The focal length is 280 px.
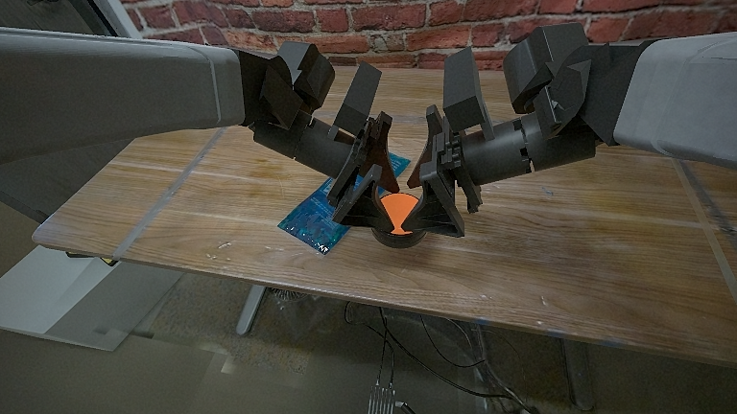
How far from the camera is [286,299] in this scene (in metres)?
1.270

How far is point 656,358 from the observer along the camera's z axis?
0.794m

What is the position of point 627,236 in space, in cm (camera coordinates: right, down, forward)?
(43.6, 4.9, 46.6)

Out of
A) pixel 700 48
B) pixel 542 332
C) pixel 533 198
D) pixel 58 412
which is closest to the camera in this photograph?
pixel 700 48

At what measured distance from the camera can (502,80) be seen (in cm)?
78.5

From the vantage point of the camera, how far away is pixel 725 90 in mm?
121

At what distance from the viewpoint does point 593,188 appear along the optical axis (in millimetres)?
532

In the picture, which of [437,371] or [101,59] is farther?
[437,371]

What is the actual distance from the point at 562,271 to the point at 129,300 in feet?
5.269

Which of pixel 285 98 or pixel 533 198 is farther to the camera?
pixel 533 198

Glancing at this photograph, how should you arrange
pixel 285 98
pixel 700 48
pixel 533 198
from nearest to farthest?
pixel 700 48, pixel 285 98, pixel 533 198

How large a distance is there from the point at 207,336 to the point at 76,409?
0.517 m

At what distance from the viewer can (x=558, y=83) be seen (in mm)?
198

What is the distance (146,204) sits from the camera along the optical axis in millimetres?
576

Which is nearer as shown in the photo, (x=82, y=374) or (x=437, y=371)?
(x=437, y=371)

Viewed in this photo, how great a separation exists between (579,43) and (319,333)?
1275 mm

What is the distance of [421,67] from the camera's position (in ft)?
2.893

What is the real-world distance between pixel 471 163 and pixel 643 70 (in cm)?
14.0

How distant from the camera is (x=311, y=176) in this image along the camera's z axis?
596 millimetres

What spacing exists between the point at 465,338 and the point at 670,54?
1.248 meters

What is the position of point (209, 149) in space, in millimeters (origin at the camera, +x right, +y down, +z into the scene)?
(-389, -142, 676)

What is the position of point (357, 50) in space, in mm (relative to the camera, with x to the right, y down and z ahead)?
(-33, -475, 836)

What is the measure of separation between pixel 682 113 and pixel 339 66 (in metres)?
0.900
